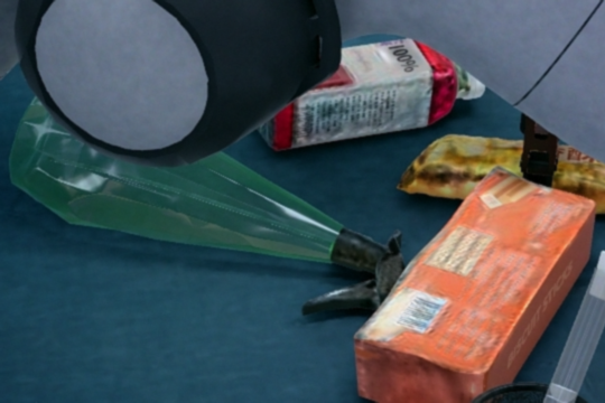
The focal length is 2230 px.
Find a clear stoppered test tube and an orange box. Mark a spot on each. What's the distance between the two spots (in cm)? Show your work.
Clear stoppered test tube: pixel (562, 391), depth ≈ 135.9 cm
Orange box: pixel (469, 312), depth ≈ 149.2 cm
Difference in the image plane ≈ 6.5 cm
Depth difference = 149.2 − 135.9 = 13.3 cm
Total distance = √(difference in the image plane² + depth difference²) = √(6.5² + 13.3²) = 14.8 cm
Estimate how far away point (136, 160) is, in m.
0.820
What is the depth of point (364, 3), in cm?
81.0
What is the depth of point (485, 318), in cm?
148.8
